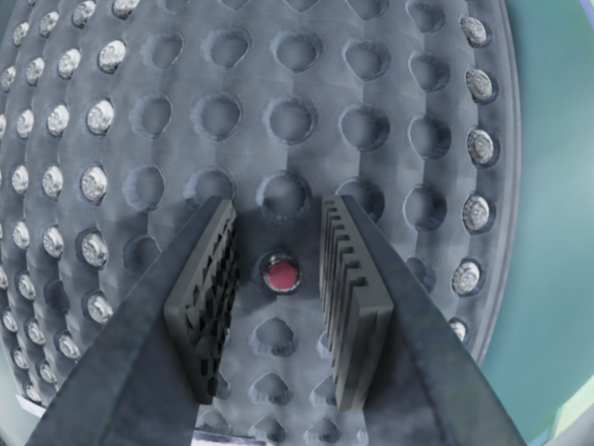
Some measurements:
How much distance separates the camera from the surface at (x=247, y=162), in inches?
2.7
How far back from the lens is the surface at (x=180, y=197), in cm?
6.8
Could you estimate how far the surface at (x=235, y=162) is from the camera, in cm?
6.8
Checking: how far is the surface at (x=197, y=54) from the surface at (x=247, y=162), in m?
0.033
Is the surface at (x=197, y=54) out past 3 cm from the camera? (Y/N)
Y
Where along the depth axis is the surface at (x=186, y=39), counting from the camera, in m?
0.063
